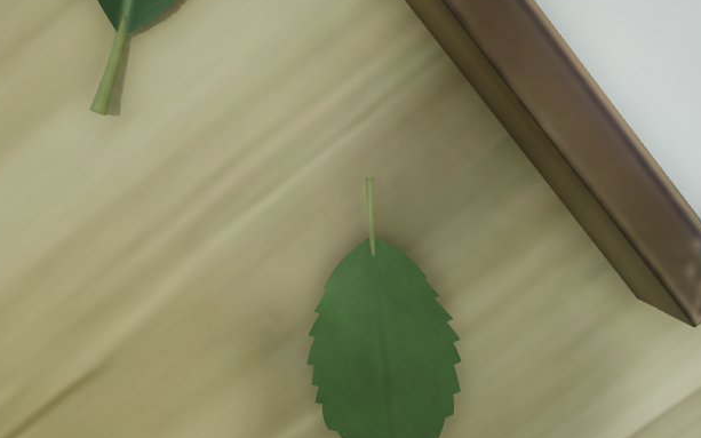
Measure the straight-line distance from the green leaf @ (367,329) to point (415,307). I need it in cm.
1.5 centimeters.
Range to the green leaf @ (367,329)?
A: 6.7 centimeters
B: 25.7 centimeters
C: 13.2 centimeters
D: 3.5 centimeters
C
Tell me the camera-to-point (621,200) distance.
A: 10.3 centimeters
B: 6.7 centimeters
A
